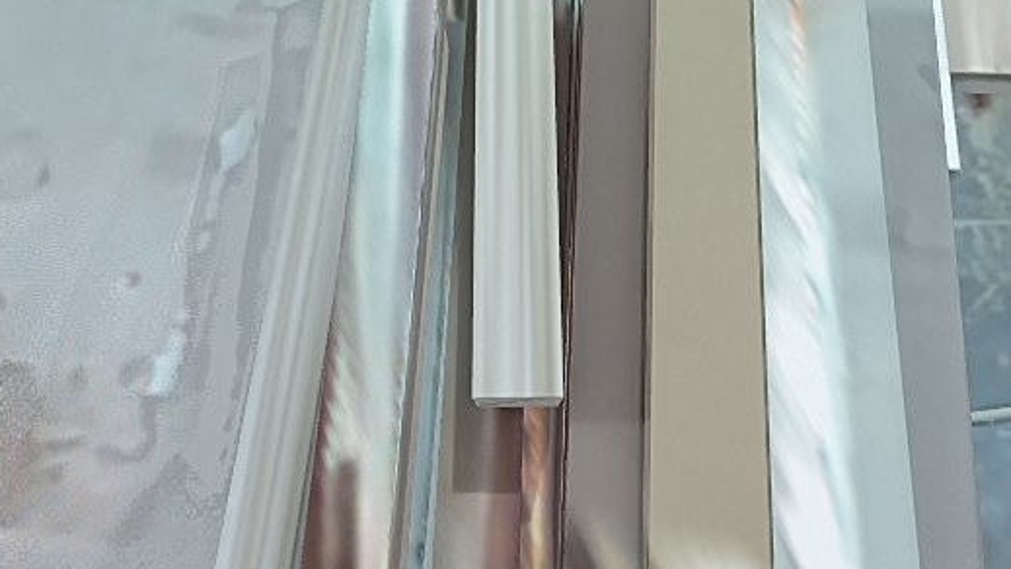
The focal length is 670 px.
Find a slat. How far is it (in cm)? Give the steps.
Location: (388, 326)
Endpoints: (335, 295), (422, 302)
Apparent span = sqrt((422 - 335)**2 + (302 - 295)**2) = 87 px
True span ~ 2.3 cm
Depth = focal length * true span / apparent span = 670 * 2.3 / 87 = 17.7 cm
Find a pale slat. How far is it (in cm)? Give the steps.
Location: (519, 199)
Endpoints: (475, 95), (554, 95)
Apparent span = 554 - 475 = 79 px
True span ~ 2.2 cm
Depth = focal length * true span / apparent span = 670 * 2.2 / 79 = 18.7 cm
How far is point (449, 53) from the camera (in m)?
0.239
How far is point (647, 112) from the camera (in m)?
0.210
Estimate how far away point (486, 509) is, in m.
0.172
